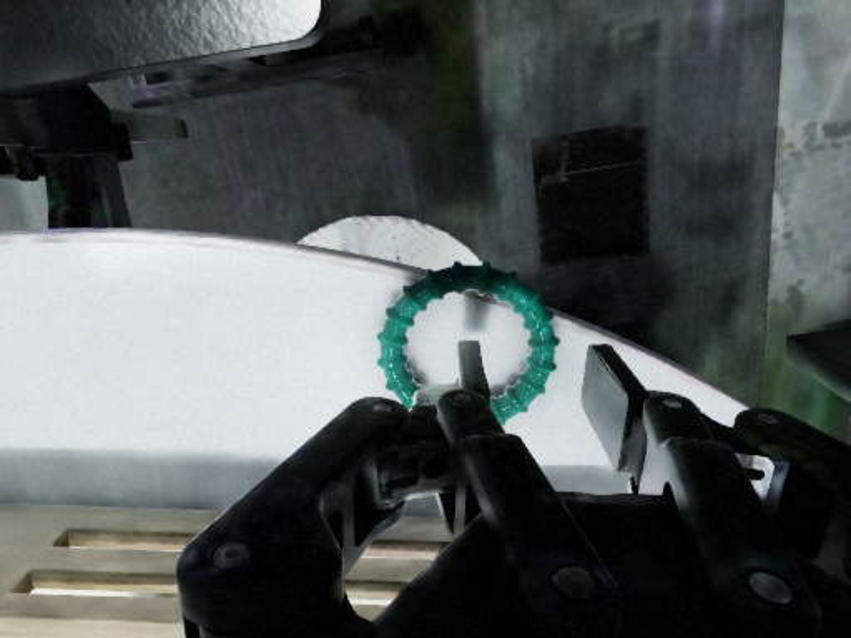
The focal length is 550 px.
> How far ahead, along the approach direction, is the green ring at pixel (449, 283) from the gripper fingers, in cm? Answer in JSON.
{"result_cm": 1.5}
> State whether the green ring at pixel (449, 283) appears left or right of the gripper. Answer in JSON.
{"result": "left"}
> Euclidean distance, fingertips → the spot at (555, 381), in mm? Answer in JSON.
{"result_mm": 34}
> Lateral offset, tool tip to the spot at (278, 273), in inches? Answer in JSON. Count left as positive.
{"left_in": 3.3}
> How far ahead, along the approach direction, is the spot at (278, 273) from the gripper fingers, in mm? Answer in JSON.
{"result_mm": 25}
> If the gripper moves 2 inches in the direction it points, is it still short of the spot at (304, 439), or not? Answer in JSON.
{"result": false}
